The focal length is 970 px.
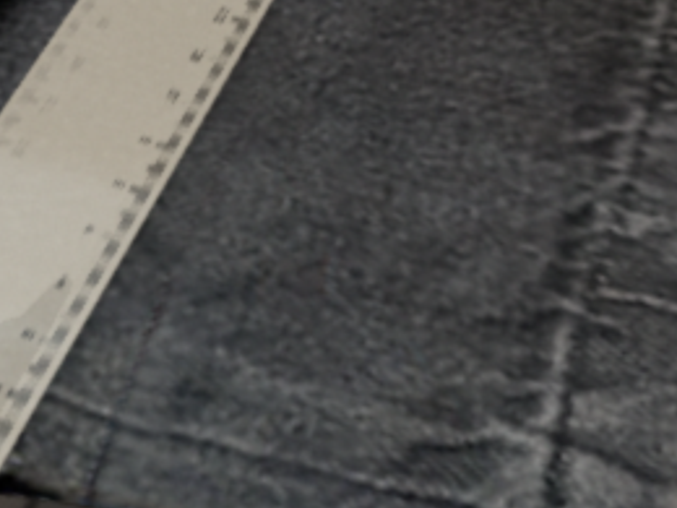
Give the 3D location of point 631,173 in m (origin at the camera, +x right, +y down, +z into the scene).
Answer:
(0.053, -0.014, 0.171)

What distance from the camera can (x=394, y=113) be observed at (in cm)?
17.9

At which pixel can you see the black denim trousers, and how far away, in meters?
(532, 32), 0.186 meters

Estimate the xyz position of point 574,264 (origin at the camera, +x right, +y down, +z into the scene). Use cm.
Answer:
(4.0, 0.2, 16.3)

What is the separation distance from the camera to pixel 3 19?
7.54 inches

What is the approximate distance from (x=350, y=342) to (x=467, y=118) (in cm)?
4.9

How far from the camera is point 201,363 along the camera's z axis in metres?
0.158

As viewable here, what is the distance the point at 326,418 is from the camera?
0.152 metres

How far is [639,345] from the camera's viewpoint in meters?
0.155

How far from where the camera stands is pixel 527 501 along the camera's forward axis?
0.473 feet

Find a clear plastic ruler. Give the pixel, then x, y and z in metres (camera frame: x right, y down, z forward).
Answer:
(27,261), at (-0.051, 0.002, 0.165)

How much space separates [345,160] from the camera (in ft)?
0.571

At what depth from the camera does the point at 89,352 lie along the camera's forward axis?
0.521 ft
